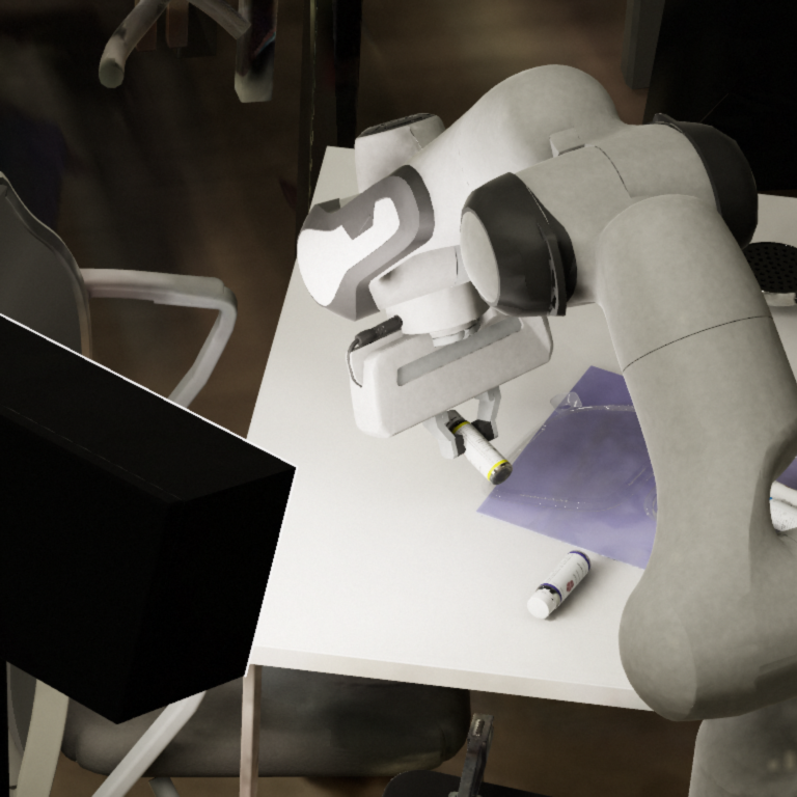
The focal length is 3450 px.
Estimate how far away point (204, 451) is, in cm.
248.2
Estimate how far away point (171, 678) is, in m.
2.47
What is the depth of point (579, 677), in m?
2.87
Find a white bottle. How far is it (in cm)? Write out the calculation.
Position in the image: (472, 442)
Edge pixels: (453, 425), (506, 479)
Span in pixels = √((506 − 453)² + (479 − 425)²) = 76 px
True span ≈ 6.6 cm
Distance from the camera = focal length × true span ÷ span in pixels = 3450 × 6.6 ÷ 76 = 299.6 cm
